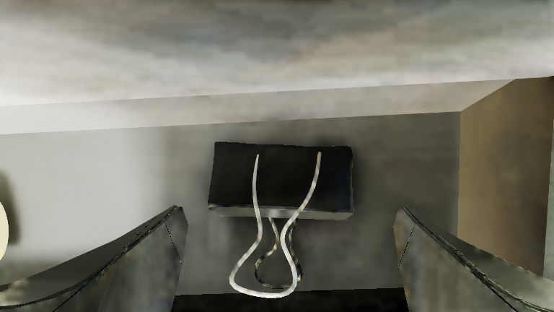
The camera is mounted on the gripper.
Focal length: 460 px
3D dist point (96, 240) to the black binder clip at (234, 181) (cm): 6.7
point (288, 92) ↔ point (229, 42) distance (cm): 7.6
measured distance point (260, 84) to point (327, 76) (cm): 1.5
estimated depth of point (327, 76) (cm): 9.0
the black binder clip at (234, 181) depth (cm): 16.3
distance camera to point (288, 92) (cm): 13.1
point (96, 240) to point (166, 88) depth separation (cm): 8.9
closer: point (229, 42) or point (260, 84): point (229, 42)
